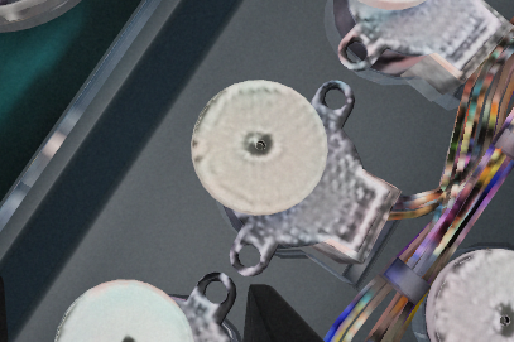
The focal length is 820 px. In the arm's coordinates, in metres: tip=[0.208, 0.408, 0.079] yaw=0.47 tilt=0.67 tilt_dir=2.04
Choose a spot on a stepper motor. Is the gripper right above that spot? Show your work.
Stepper motor: pixel (407, 25)
Spot straight below the gripper: (126, 310)
Error right in the picture ≈ 0.048 m
Error up in the picture ≈ 0.050 m
Picture right, in the arm's axes = (cos(yaw), sin(yaw)) = (cos(0.47), sin(0.47)) = (0.892, 0.453)
Picture up, in the arm's axes = (-sin(yaw), cos(yaw)) = (-0.453, 0.892)
Move = error right × picture right + error up × picture up = 0.048 × (0.892, 0.453) + 0.050 × (-0.453, 0.892) = (0.020, 0.066) m
New position = tip + move = (0.208, 0.408) + (0.020, 0.066) = (0.228, 0.474) m
Length of the move = √(0.020² + 0.066²) = 0.069 m
Lined up (within 0.02 m)? 0.069 ≥ 0.02, so no
